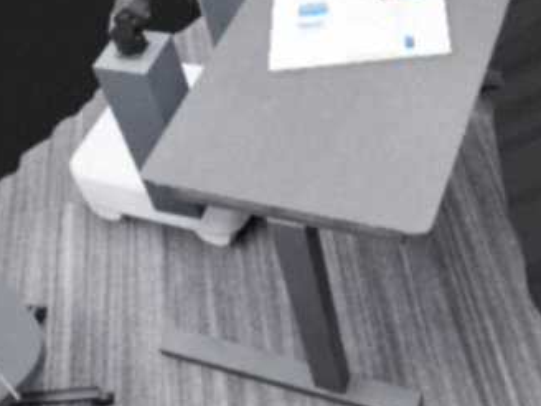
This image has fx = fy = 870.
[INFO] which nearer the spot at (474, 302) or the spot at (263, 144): spot at (263, 144)
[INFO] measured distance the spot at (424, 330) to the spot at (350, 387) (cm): 26
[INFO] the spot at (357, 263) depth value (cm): 242
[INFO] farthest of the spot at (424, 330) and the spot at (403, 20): spot at (424, 330)
